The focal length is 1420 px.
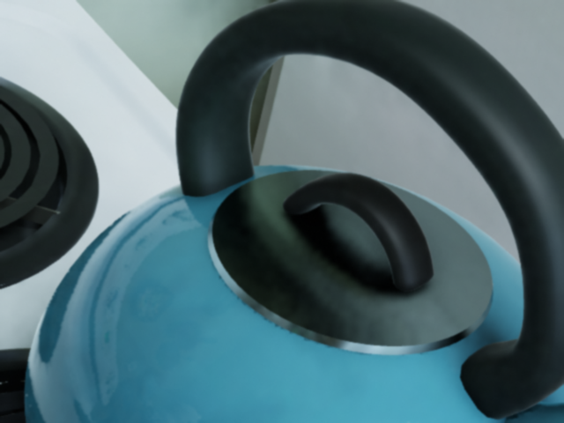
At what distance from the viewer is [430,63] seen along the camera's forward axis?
15.65 inches

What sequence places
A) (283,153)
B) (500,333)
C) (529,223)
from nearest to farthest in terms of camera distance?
(529,223)
(500,333)
(283,153)

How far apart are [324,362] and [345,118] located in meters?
0.562

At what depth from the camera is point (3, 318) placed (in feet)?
1.867

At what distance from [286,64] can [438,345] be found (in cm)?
60.5

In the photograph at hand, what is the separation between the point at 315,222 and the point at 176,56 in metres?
0.673

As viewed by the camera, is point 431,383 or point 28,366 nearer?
point 431,383

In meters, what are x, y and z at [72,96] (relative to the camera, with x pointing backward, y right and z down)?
(-0.715, -0.106, -0.058)

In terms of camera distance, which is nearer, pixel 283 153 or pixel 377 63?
pixel 377 63

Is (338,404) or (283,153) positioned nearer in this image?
(338,404)

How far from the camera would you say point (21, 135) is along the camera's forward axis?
66.1 cm

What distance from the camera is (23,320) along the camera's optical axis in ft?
1.873

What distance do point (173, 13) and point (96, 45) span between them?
338 mm

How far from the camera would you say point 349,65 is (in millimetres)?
954

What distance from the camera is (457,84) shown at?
0.394 metres

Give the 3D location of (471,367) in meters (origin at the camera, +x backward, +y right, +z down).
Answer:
(-0.427, 0.057, 0.047)

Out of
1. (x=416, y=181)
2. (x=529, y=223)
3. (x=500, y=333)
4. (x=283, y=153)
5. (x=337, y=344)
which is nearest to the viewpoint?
(x=529, y=223)

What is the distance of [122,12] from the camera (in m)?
1.055

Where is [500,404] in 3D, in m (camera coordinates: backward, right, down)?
(-0.418, 0.065, 0.057)

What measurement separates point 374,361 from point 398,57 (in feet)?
0.296

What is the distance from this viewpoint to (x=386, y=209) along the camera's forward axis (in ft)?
1.438

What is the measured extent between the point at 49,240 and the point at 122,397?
0.198m

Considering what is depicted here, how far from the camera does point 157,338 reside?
0.427 meters
